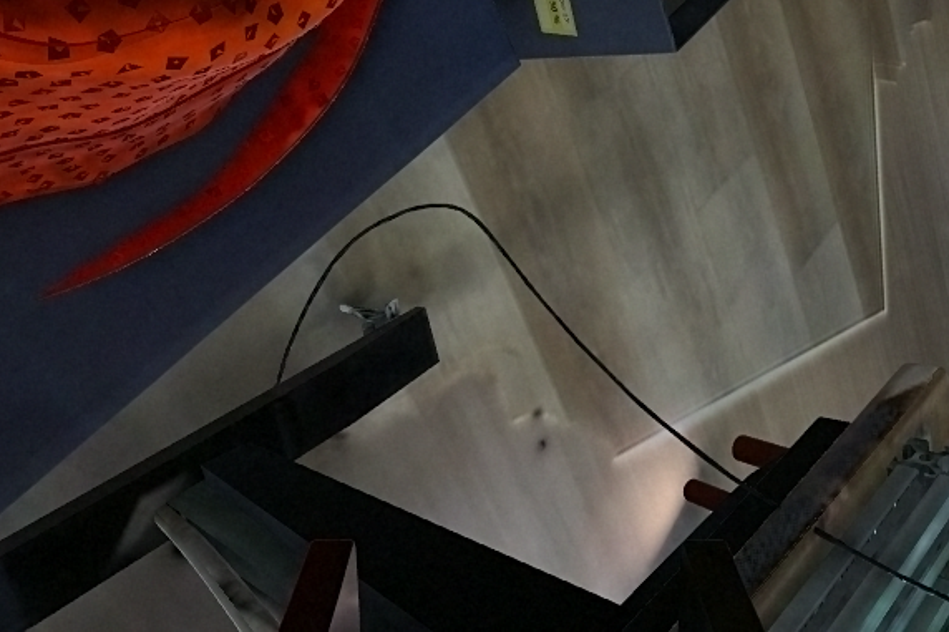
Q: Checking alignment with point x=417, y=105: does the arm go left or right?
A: left
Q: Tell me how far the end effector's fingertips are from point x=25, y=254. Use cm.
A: ~17.6 cm
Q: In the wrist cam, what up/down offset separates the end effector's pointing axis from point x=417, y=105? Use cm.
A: up by 6.9 cm
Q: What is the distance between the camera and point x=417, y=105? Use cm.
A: ~36.2 cm
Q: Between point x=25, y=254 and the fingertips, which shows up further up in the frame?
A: point x=25, y=254
